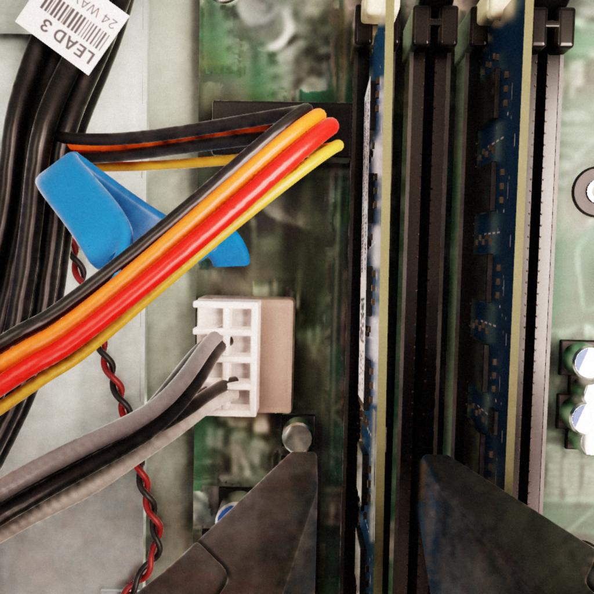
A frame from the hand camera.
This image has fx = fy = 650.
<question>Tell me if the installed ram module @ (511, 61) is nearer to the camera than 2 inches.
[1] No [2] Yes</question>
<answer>1</answer>
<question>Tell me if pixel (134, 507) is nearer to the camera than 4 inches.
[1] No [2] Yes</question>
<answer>1</answer>
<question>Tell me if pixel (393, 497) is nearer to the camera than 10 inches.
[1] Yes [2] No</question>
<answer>1</answer>
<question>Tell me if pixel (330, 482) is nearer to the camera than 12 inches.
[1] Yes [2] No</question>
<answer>1</answer>
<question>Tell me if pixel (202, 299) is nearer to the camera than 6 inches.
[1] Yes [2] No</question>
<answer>1</answer>
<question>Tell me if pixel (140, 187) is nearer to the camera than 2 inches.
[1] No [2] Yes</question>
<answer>1</answer>
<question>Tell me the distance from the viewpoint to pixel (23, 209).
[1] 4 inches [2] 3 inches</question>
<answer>1</answer>
